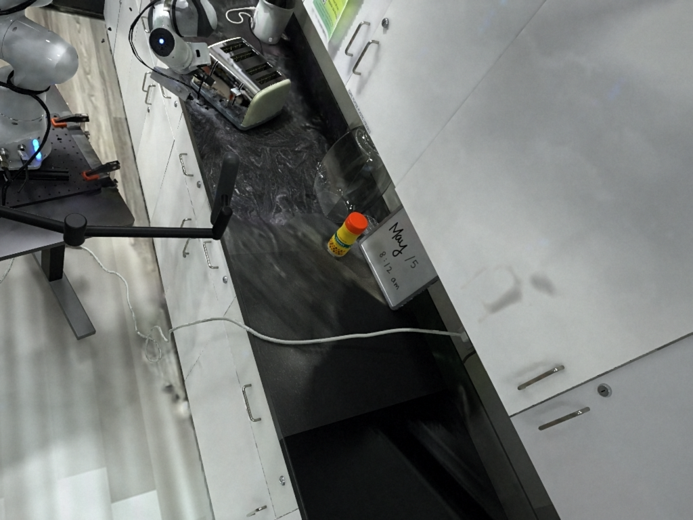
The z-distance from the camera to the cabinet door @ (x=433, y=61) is 1.14 meters.
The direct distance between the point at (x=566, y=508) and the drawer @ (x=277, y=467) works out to 0.71 meters.
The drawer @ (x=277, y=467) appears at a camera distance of 1.30 meters.
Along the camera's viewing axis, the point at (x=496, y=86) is 0.99 meters out.
